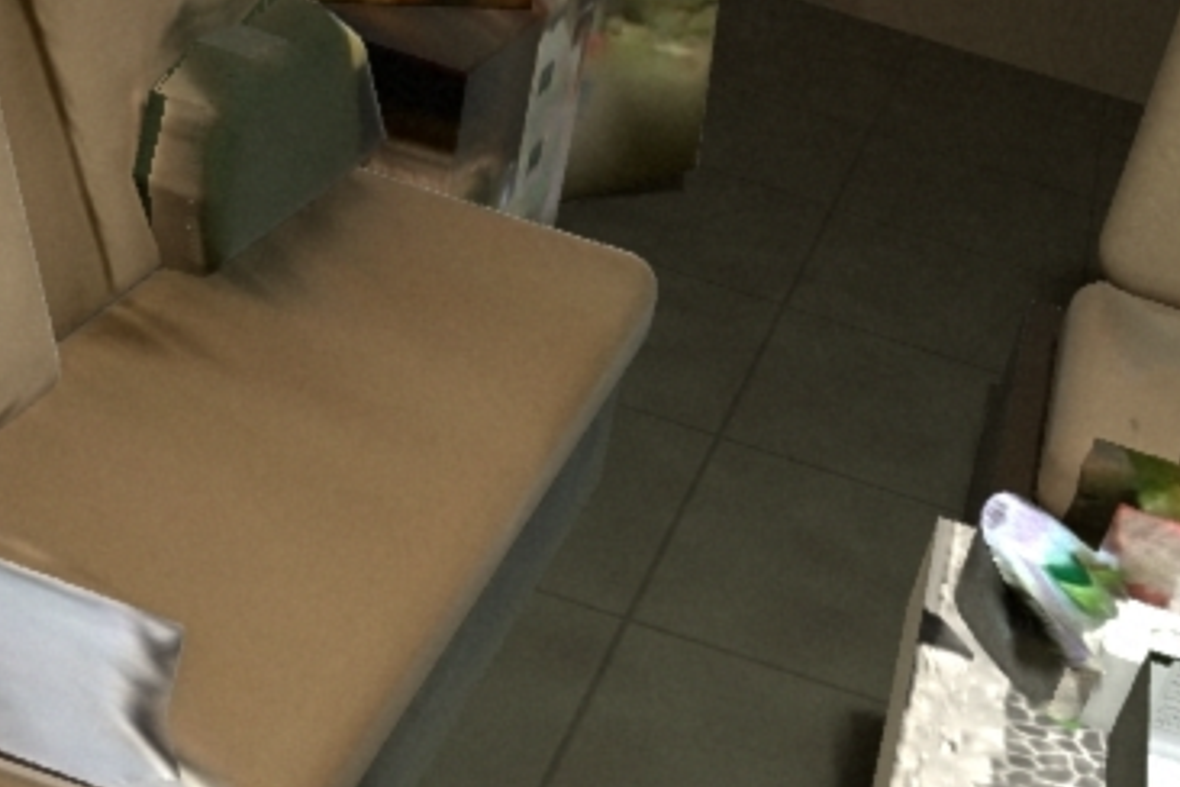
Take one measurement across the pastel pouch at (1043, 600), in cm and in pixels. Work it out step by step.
Physical size ≈ 15.7 cm
Edges: (993, 664), (1086, 548)
Apparent size = √((1086 − 993)² + (664 − 548)²) = 149 px
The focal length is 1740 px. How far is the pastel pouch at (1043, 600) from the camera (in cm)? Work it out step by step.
Depth = focal length × physical size ÷ apparent size = 1740 × 15.7 ÷ 149 = 183.3 cm
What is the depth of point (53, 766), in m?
1.376
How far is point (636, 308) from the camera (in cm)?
237.6
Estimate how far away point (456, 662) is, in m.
2.099
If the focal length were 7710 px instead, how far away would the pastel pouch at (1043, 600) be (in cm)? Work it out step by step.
Depth = focal length × physical size ÷ apparent size = 7710 × 15.7 ÷ 149 = 812.4 cm
